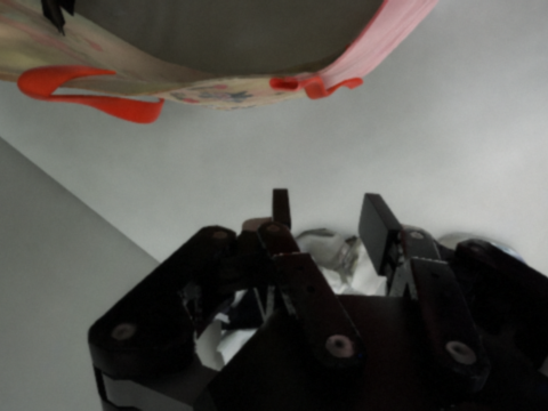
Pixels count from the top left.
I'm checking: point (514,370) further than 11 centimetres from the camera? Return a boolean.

false

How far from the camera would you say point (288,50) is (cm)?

approx. 28.4 centimetres

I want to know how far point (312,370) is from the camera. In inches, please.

approx. 2.9 inches

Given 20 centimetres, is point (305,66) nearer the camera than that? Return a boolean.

false

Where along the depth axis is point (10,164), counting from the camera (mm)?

approx. 543 millimetres

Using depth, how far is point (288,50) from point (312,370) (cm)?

approx. 26.2 centimetres

